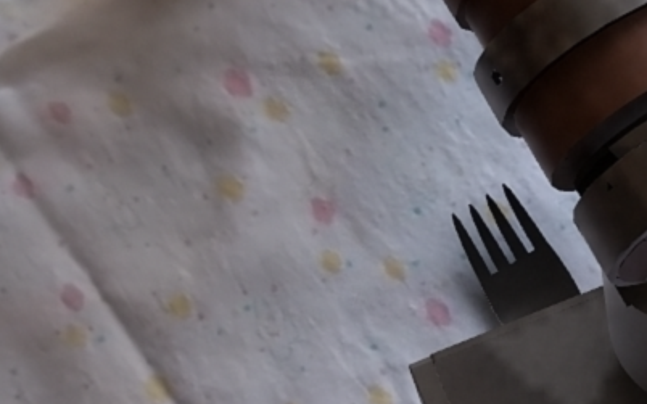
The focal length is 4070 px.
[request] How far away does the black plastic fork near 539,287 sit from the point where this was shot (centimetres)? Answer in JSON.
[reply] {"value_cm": 133.0}
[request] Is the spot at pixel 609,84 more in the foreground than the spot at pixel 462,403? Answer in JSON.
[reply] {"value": true}
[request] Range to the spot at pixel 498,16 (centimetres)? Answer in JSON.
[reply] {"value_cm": 88.3}
